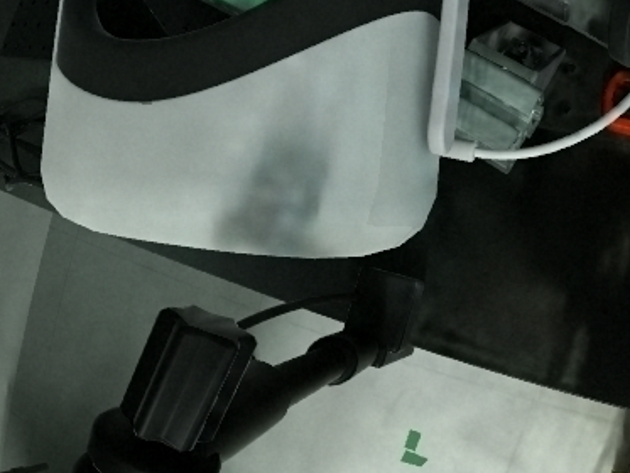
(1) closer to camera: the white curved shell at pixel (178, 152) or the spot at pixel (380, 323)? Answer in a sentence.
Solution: The closer one is the white curved shell at pixel (178, 152).
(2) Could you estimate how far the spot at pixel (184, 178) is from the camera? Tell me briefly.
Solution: 0.182 m or so.
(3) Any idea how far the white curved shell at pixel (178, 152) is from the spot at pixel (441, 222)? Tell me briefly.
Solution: Roughly 0.179 m in a straight line.
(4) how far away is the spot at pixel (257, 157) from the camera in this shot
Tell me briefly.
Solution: Depth: 0.174 m.
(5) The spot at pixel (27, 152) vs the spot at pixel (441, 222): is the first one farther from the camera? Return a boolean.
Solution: True
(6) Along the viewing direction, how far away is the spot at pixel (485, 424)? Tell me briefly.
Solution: It's about 0.994 m away.
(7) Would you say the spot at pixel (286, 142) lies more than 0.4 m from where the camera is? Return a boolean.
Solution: False
